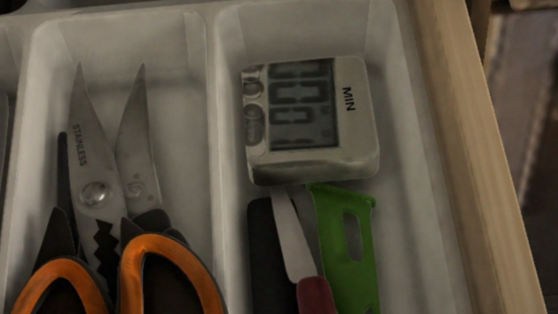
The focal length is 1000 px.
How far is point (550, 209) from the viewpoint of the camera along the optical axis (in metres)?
0.636

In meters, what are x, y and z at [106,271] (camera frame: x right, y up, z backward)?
(-0.075, -0.050, -0.431)

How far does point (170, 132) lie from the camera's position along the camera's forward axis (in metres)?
0.520

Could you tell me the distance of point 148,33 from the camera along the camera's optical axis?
1.688 ft

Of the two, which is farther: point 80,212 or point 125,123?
point 125,123

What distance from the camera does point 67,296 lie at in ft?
1.358

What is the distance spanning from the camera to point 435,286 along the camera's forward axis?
42.9cm

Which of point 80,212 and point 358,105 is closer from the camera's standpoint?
point 80,212

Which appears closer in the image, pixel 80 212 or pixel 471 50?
pixel 471 50

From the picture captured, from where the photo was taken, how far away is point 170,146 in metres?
0.514

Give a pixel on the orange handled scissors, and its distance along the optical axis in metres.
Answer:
(143, 269), 0.420 metres

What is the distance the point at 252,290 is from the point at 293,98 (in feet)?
0.336

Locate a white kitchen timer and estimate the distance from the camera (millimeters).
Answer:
(299, 101), 494 millimeters

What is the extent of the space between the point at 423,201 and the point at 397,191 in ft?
0.142

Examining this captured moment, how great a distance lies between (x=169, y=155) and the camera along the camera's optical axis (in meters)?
0.511

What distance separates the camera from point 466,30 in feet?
1.410

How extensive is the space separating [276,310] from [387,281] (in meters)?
0.055

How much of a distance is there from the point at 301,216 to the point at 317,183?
0.059 ft

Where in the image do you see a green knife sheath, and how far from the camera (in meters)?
(351, 287), 0.451 meters

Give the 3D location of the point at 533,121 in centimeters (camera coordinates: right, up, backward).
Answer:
(14.3, 2.0, -56.3)
